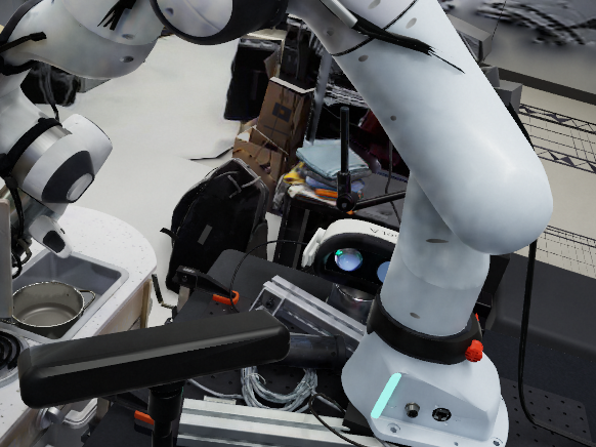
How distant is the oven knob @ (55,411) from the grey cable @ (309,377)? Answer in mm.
425 mm

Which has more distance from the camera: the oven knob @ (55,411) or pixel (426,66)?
the oven knob @ (55,411)

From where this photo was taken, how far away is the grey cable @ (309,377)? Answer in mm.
872 mm

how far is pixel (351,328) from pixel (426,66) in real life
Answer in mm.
501 mm

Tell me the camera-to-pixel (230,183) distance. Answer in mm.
2066 mm

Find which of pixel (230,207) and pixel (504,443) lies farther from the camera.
pixel (230,207)

